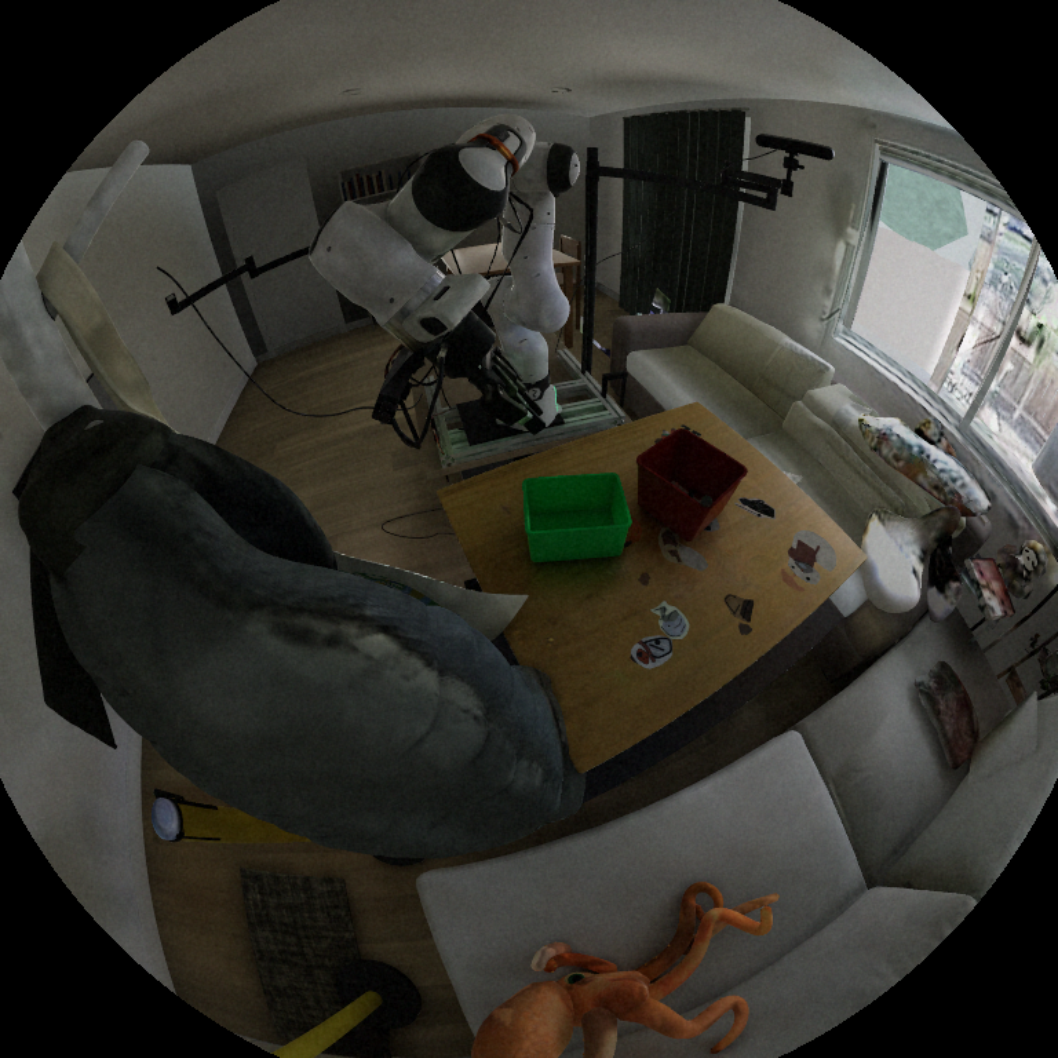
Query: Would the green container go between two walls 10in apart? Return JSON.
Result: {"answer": true}
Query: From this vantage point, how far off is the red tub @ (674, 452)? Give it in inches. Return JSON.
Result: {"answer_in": 25.0}
